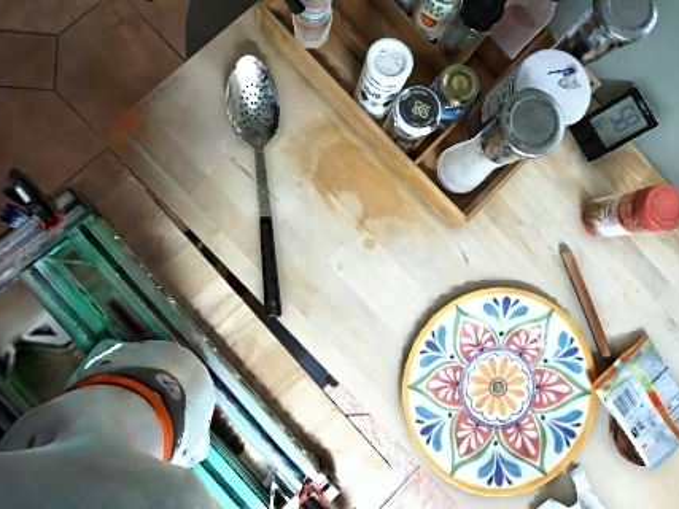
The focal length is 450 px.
**Question:** How far into the scene is the colourful patterned plate at 531,419, counting from the camera, in meters? Answer in a sentence.
**Answer:** Along the camera's viewing axis, the colourful patterned plate at 531,419 is 0.584 m out.

**Question:** Give me the depth of the container at 315,16. I need it in meters. Answer in a sentence.
**Answer:** The container at 315,16 lies at roughly 0.485 m from the camera.

**Question:** Determine the distance from the digital thermometer at 592,134 to the point at 40,322. I need it in meters. Answer in a sentence.
**Answer:** Between the digital thermometer at 592,134 and the point at 40,322, the distance is 0.773 m.

**Question:** From the camera, how far is the digital thermometer at 592,134, in meters? Answer in a sentence.
**Answer:** The digital thermometer at 592,134 lies at roughly 0.590 m from the camera.

**Question:** How far are the point at 358,309 and the colourful patterned plate at 531,419 from each other, in meters? Answer in a sentence.
**Answer:** A straight line from the point at 358,309 to the colourful patterned plate at 531,419 would be 0.275 m long.

**Question:** How far are the container at 315,16 and the point at 579,11 from each other, in meters? Answer in a sentence.
**Answer:** The actual distance between the container at 315,16 and the point at 579,11 is close to 0.337 m.

**Question:** Between the point at 333,237 and the point at 29,274, what's the distance, in meters? Answer in a sentence.
**Answer:** The vector from the point at 333,237 to the point at 29,274 has a length of 0.375 m.

**Question:** Quick one: depth of the point at 605,285, in meters? Answer in a sentence.
**Answer:** Relative to the camera, the point at 605,285 sits at a depth of 0.609 m.

